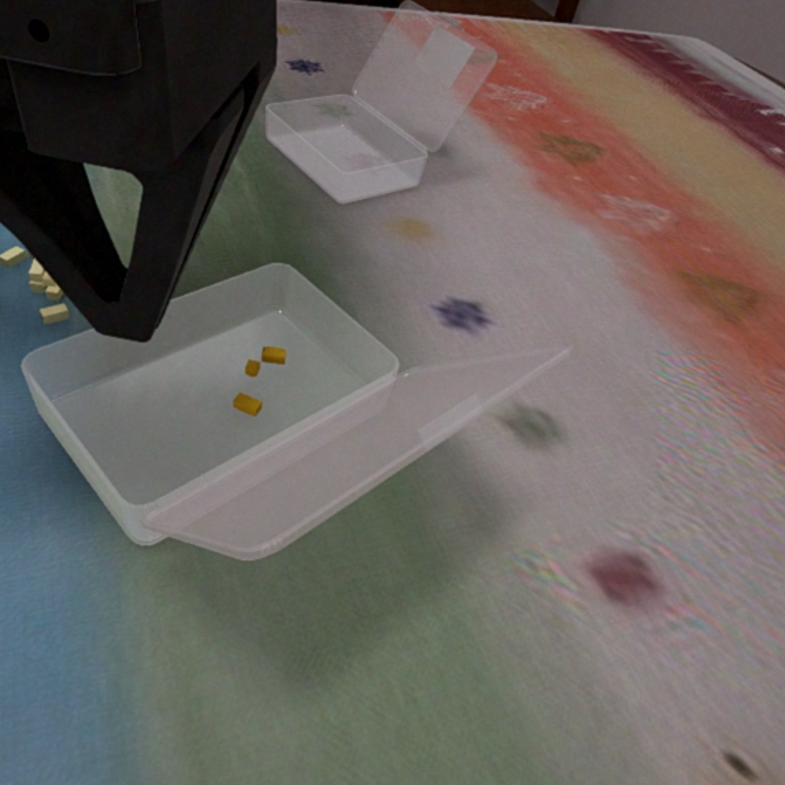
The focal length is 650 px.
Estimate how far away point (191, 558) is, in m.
0.173
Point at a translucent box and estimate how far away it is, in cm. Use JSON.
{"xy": [108, 421], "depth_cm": 19.8}
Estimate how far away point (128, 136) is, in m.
0.090
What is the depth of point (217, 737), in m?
0.145
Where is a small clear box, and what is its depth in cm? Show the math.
Location: (389, 89)
Opposite edges: (311, 179), (453, 20)
Size in pixels = √((453 − 311)² + (179 − 20)²) = 213 px
Actual size ≈ 10.5 cm
Distance = focal length × actual size / size in pixels = 650 × 10.5 / 213 = 32.0 cm
